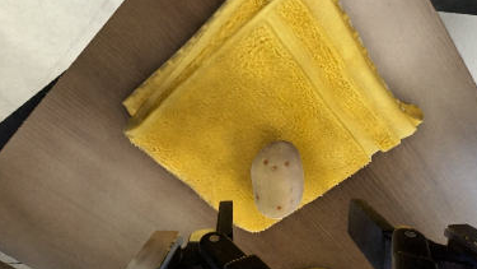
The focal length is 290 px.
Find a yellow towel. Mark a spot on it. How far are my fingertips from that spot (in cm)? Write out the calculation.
Where the fingertips would meet: pixel (289, 211), depth ≈ 16.8 cm
Yellow towel: pixel (261, 51), depth ≈ 19.8 cm
Forward = object depth - fingertip depth = 19.8 - 16.8 = 3.0 cm
Right of the fingertips ≈ -1.4 cm
Down from the fingertips ≈ -10.1 cm
Straight-line distance = √(forward² + right² + down²) = √(3.0² + (-1.4)² + (-10.1)²) = 10.6 cm
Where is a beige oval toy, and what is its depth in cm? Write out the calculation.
Location: (280, 176)
Edges: (272, 141), (283, 217)
Apparent size = √((283 - 272)² + (217 - 141)²) = 77 px
Real size ≈ 5.6 cm
Depth = focal length × real size / apparent size = 290 × 5.6 / 77 = 21.1 cm
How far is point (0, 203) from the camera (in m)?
0.28
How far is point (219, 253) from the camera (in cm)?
10.5
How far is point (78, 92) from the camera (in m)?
0.23
